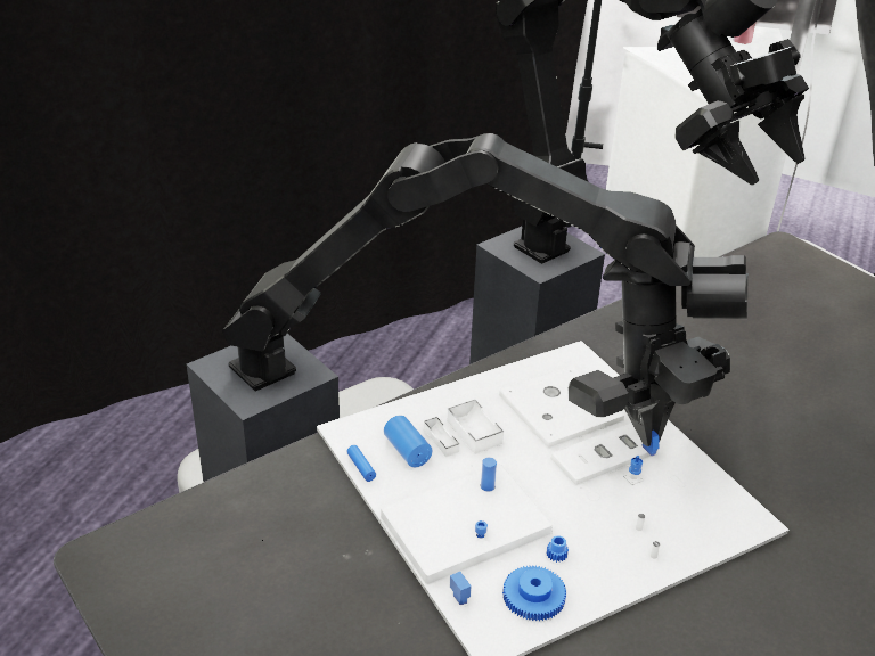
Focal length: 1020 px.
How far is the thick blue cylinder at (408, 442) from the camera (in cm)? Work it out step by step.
Physical span ≈ 6.4 cm
Edges: (389, 420), (425, 462)
Span in the image = sqrt((425 - 389)^2 + (462 - 420)^2) = 55 px
Depth = focal length * physical span / span in the image = 1020 * 6.4 / 55 = 118.7 cm
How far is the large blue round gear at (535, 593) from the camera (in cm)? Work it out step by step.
Physical span ≈ 6.2 cm
Edges: (502, 593), (566, 593)
Span in the image = 566 - 502 = 64 px
Depth = focal length * physical span / span in the image = 1020 * 6.2 / 64 = 98.8 cm
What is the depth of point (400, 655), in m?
0.954
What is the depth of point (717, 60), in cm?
116.9
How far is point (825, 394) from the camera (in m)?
1.293
